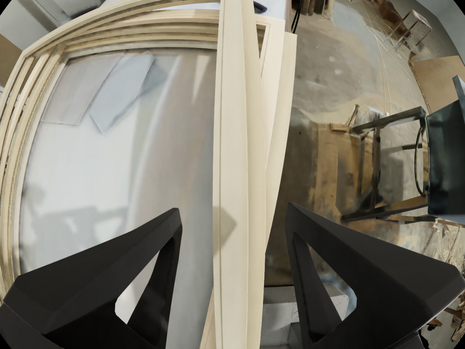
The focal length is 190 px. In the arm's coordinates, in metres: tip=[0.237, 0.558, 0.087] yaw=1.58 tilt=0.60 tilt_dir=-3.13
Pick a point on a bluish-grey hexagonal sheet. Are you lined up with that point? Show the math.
Bluish-grey hexagonal sheet: pixel (114, 109)
Spot straight below the gripper: (233, 213)
Error right in the picture ≈ -0.161 m
Error up in the picture ≈ 0.125 m
Picture right, in the arm's axes = (cos(yaw), sin(yaw)) = (cos(1.58), sin(1.58)) = (-0.009, 1.000)
Picture up, in the arm's axes = (-sin(yaw), cos(yaw)) = (-1.000, -0.009)
Move = error right × picture right + error up × picture up = -0.161 × (-0.009, 1.000) + 0.125 × (-1.000, -0.009) = (-0.124, -0.162) m
Target = tip + move = (0.237, 0.558) + (-0.124, -0.162) = (0.113, 0.396) m
Distance to move = √((-0.124)² + (-0.162)²) = 0.204 m
Lined up (within 0.02 m)? 0.204 ≥ 0.02, so no
